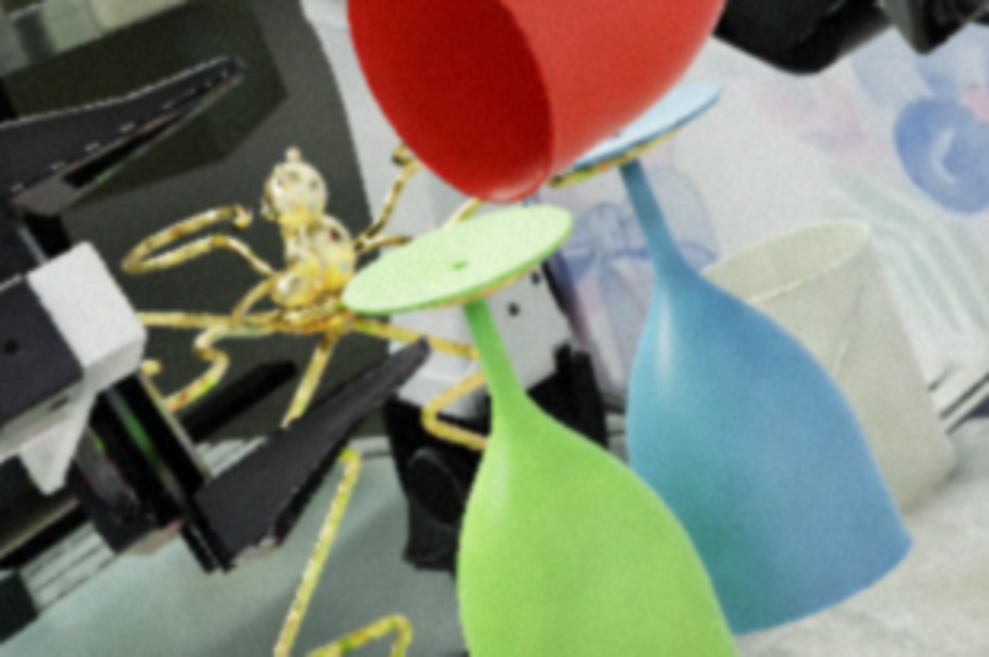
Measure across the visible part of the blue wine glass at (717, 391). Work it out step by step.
Actual span: about 6.7 cm
Opposite edges: (628, 447), (801, 341)
Span in the image = sqrt((801 - 628)^2 + (447 - 341)^2) = 203 px
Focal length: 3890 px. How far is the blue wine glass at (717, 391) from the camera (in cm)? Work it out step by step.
Depth = focal length * actual span / span in the image = 3890 * 6.7 / 203 = 128.4 cm
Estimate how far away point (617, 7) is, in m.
1.047
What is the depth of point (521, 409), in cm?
120.0
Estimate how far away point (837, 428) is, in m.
1.267
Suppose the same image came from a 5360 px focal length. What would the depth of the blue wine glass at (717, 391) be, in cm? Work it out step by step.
Depth = focal length * actual span / span in the image = 5360 * 6.7 / 203 = 176.9 cm
